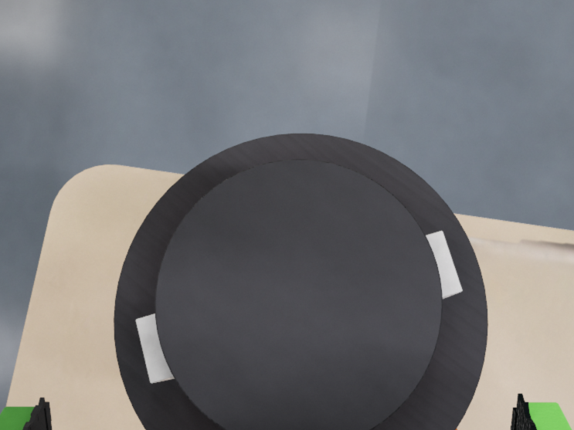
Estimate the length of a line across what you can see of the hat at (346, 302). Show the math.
Real size ≈ 12.3 cm
Edges: (115, 302), (486, 302)
Size in the image = 486 − 115 = 371 px
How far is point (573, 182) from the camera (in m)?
1.391
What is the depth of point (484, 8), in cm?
147.0
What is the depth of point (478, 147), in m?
1.407
